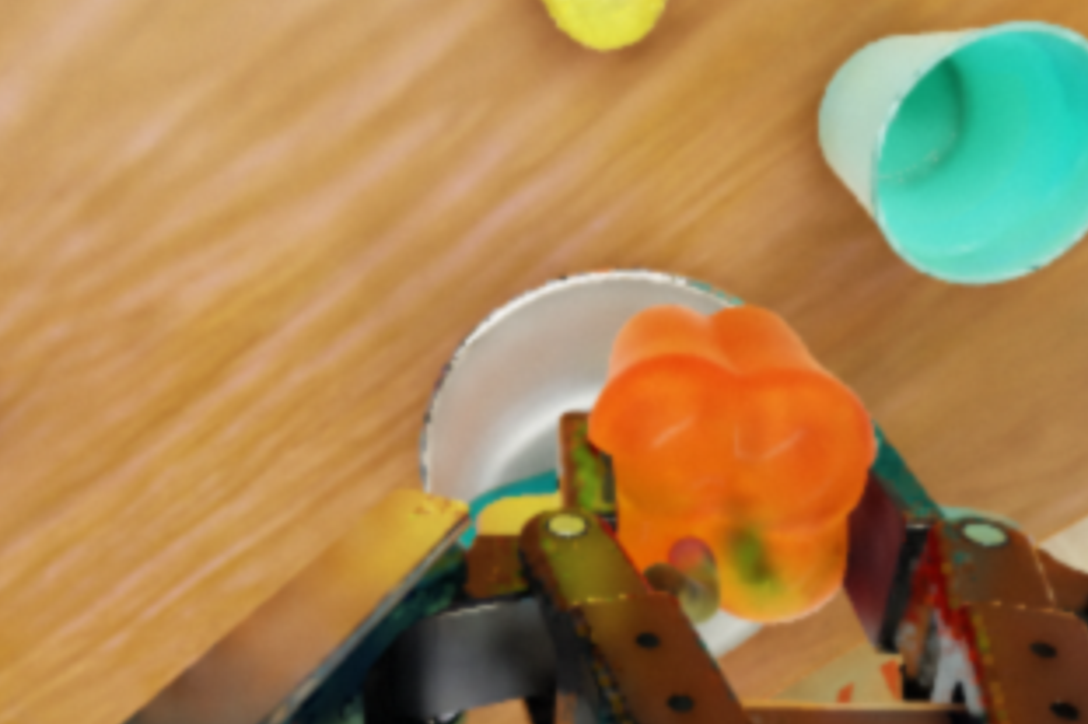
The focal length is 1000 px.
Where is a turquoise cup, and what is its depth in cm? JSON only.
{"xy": [1019, 134], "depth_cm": 23.1}
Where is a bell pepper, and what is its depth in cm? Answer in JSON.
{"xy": [792, 442], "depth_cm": 14.1}
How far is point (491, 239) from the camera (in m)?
0.272
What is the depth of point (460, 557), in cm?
11.6
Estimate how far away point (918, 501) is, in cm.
13.6
